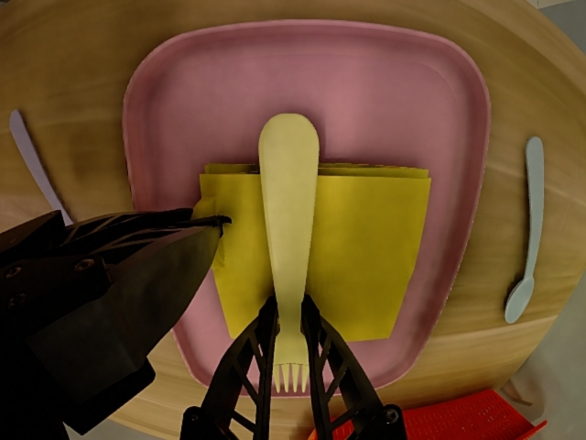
If you stretched a string from the light blue plastic spoon near x=537, y=191 straight to the light purple plastic knife near x=24, y=136, how long would it be? Answer in a sentence. Answer: The light blue plastic spoon near x=537, y=191 and the light purple plastic knife near x=24, y=136 sit about 350 mm from each other.
what is distance between pixel x=409, y=241 and the yellow plastic fork near x=287, y=241
Answer in a sentence. Answer: The distance of pixel x=409, y=241 from the yellow plastic fork near x=287, y=241 is about 53 mm.
nearer the camera? pixel x=112, y=234 or the light purple plastic knife near x=24, y=136
Answer in a sentence. Answer: Depth-wise, of pixel x=112, y=234 and the light purple plastic knife near x=24, y=136, the nearer is pixel x=112, y=234.
Please tell me the depth of the yellow plastic fork near x=287, y=241 as seen from the camera. Answer in a sentence. Answer: Relative to the camera, the yellow plastic fork near x=287, y=241 sits at a depth of 102 mm.
Give me the depth of pixel x=409, y=241. Tell me briefly. Answer: Pixel x=409, y=241 has a depth from the camera of 104 mm.
please estimate depth for pixel x=26, y=177
Answer in a sentence. Answer: From where the picture was taken, pixel x=26, y=177 is about 113 mm away.
Pixel x=101, y=13 is how far from pixel x=26, y=177? Answer in a sentence. Answer: The real-world distance between pixel x=26, y=177 and pixel x=101, y=13 is approximately 129 mm.
Say the depth of the light blue plastic spoon near x=537, y=191. Answer in a sentence. Answer: The light blue plastic spoon near x=537, y=191 has a depth from the camera of 113 mm.
